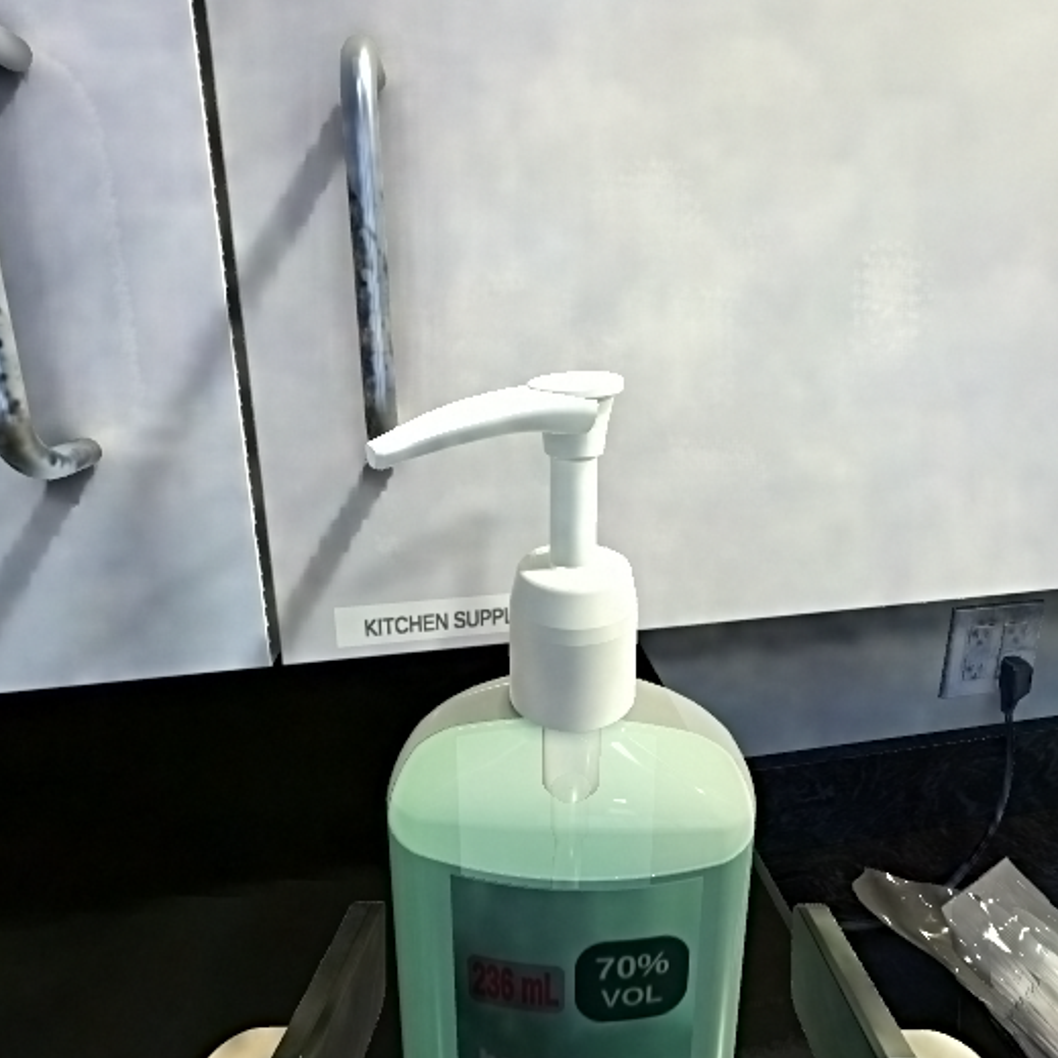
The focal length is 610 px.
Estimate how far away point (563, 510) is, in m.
0.11
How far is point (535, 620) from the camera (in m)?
0.11
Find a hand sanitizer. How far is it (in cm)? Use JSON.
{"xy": [541, 938], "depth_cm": 10.9}
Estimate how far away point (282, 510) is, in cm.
18.5
